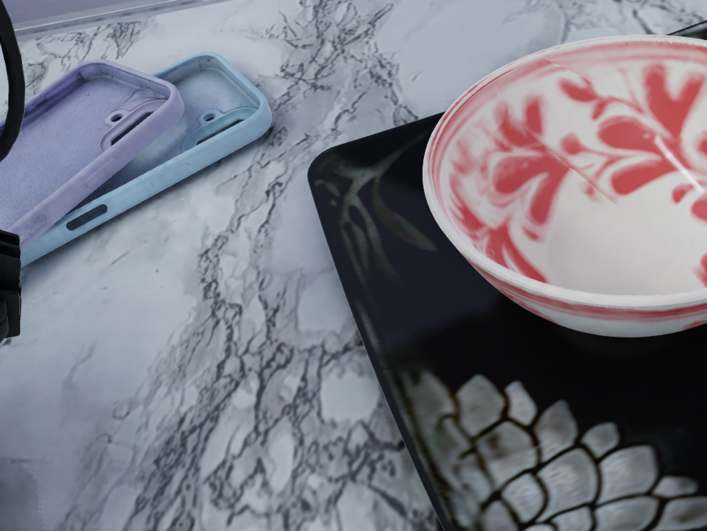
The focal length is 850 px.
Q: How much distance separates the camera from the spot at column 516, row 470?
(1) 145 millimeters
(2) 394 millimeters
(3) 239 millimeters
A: 3
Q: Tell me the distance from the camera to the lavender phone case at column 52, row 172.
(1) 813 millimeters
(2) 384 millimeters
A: 2
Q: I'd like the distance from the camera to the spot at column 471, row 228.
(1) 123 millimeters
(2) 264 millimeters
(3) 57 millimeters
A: 2
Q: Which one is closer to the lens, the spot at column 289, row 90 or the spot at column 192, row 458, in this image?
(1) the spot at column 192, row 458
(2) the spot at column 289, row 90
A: 1
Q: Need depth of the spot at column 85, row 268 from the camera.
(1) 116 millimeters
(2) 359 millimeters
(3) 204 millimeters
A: 2
